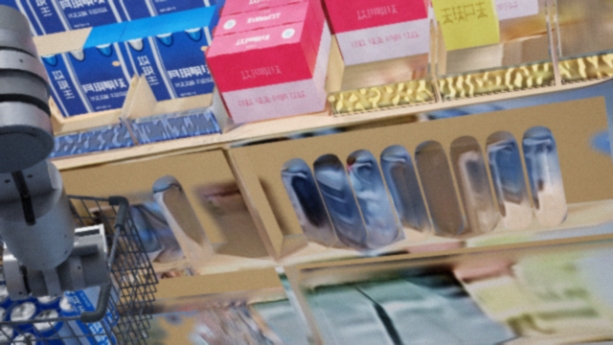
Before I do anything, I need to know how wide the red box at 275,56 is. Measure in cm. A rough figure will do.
20
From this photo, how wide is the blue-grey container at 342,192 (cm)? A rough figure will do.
6
